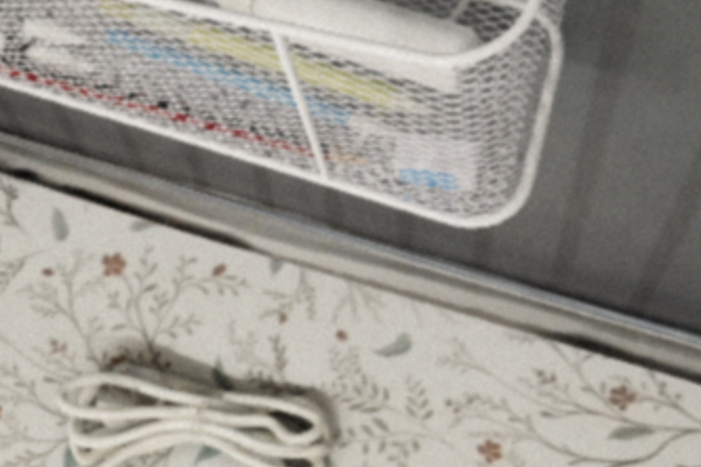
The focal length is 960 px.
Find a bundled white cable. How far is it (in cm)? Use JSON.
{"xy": [133, 400], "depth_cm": 63.6}
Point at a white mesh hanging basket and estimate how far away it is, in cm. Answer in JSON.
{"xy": [281, 32], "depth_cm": 25.0}
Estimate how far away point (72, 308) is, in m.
0.694
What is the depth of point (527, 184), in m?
0.333
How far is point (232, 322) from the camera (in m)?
0.679
